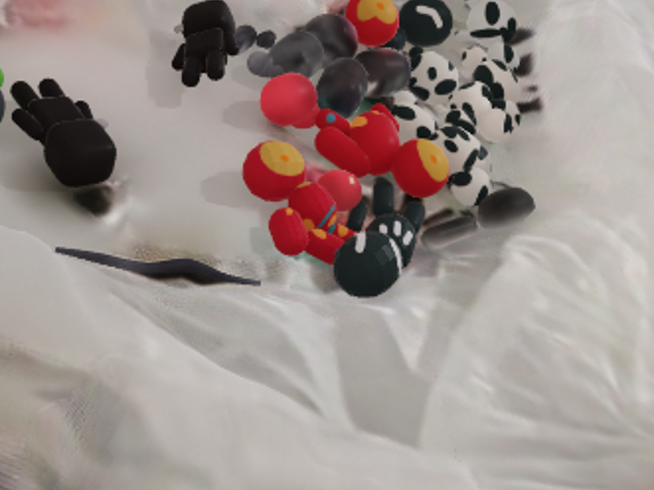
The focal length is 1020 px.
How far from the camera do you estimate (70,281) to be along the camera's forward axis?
0.816 ft

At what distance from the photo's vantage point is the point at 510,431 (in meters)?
0.297

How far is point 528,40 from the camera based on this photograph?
48.7cm

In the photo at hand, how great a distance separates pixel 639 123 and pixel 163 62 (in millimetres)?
186

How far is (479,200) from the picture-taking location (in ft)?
1.284

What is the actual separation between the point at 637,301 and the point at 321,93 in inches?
5.85

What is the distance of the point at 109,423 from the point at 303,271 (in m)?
0.120

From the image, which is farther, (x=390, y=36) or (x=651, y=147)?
(x=390, y=36)

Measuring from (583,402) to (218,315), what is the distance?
0.363ft

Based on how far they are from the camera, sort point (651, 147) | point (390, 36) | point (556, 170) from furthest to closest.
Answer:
point (390, 36)
point (556, 170)
point (651, 147)

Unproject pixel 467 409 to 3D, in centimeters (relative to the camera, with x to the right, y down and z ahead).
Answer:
(4.1, 4.8, 29.5)

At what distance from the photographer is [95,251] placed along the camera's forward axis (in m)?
0.321

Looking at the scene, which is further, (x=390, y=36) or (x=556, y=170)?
(x=390, y=36)

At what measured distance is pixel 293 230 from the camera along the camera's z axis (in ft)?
1.123

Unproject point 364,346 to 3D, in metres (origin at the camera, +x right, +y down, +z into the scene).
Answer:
(0.011, 0.030, 0.300)

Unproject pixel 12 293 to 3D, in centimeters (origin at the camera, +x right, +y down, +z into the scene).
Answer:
(-7.2, 1.1, 23.8)

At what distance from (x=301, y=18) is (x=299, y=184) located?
0.357ft

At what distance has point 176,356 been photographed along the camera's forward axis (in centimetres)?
24.5

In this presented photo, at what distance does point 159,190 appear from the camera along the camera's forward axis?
351 millimetres

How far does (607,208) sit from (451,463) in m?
0.119

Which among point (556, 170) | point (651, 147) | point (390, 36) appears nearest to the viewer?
point (651, 147)

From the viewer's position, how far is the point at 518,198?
388mm
